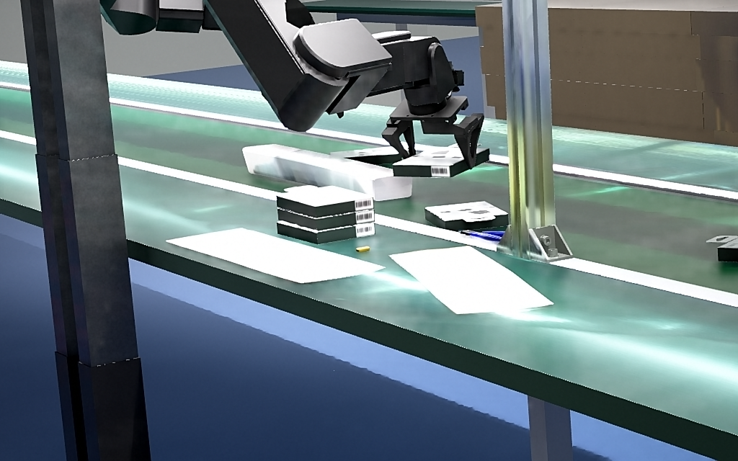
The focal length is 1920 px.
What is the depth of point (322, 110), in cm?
247.2
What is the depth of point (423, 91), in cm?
274.0
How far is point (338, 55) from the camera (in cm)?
245.8
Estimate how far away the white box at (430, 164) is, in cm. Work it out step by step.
Physical span ≈ 10.5 cm
Edge pixels: (392, 170), (464, 159)
Apparent span = √((464 - 392)² + (170 - 159)²) = 73 px
Distance from the camera = focal length × physical span / apparent span = 1920 × 10.5 / 73 = 276.2 cm
